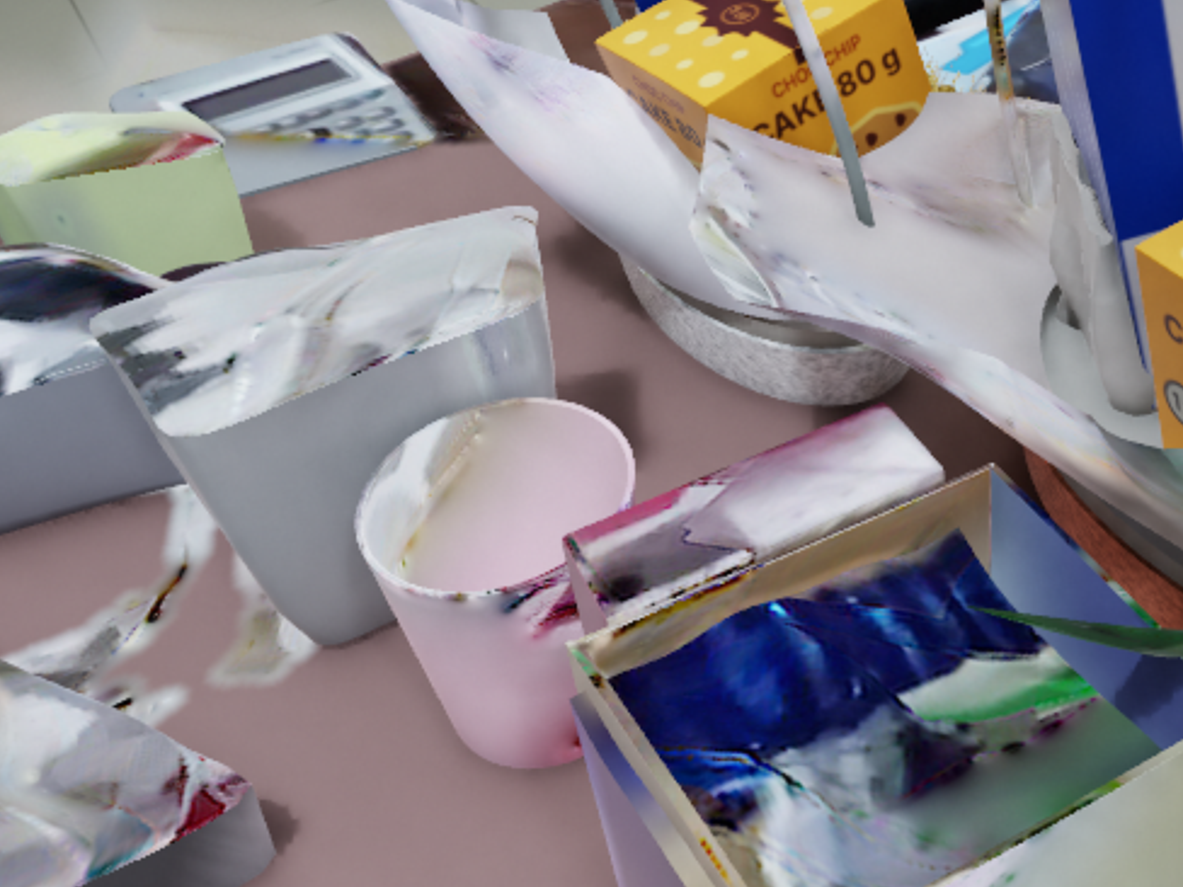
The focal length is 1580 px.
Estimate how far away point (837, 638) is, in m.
0.41
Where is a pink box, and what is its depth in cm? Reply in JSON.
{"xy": [844, 471], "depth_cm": 44.3}
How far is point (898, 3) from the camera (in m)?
0.57
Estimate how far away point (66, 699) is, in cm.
52.4
